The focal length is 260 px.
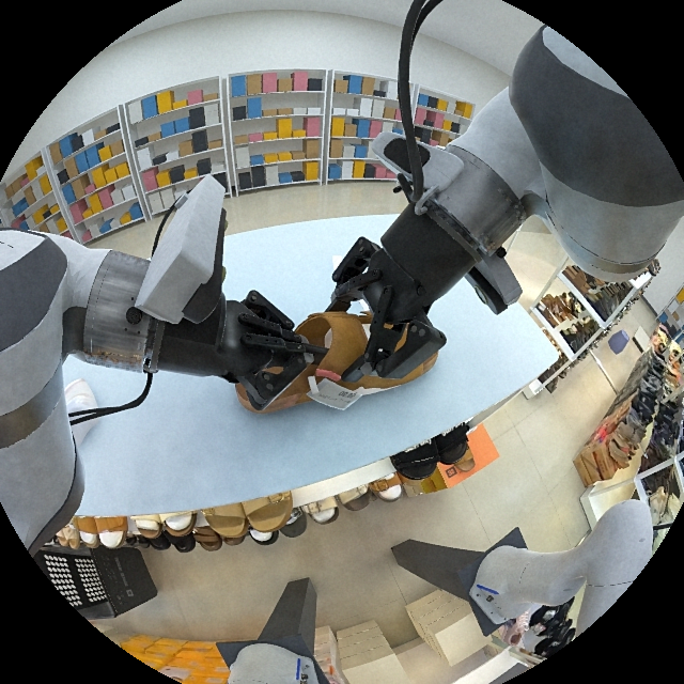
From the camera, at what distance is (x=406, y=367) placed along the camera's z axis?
0.21 metres

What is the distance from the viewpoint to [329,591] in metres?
0.88

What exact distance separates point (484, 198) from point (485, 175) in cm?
1.6

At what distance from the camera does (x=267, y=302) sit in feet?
0.84

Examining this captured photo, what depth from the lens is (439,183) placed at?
0.477 ft

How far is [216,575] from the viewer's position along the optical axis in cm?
85.7

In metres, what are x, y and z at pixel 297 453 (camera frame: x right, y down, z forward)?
(-0.045, 0.115, 0.248)

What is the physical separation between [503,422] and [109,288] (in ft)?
6.55

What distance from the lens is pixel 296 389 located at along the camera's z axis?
0.875 ft

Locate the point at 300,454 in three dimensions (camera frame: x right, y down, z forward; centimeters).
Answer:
(-4.2, 11.5, 24.7)

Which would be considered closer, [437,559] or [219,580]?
[437,559]

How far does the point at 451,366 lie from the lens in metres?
0.33

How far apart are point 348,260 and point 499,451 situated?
5.680 ft

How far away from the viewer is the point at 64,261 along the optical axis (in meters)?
0.08

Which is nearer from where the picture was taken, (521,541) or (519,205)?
(519,205)

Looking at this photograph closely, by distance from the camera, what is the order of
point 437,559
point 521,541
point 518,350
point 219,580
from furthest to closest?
point 219,580 > point 437,559 > point 521,541 > point 518,350

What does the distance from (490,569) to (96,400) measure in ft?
2.60

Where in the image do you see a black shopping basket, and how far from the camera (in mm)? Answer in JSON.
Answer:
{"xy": [138, 554], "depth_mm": 754}
